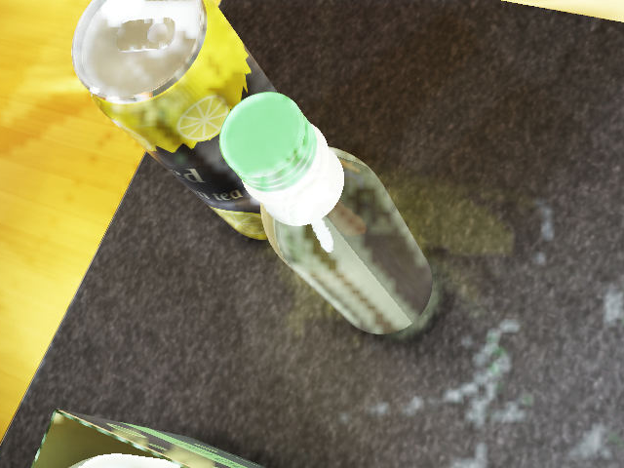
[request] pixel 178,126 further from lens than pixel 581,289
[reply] No.
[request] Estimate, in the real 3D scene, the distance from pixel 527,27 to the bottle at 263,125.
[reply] Roughly 8.9in in a straight line.
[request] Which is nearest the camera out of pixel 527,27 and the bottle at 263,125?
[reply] The bottle at 263,125 is nearer the lens.
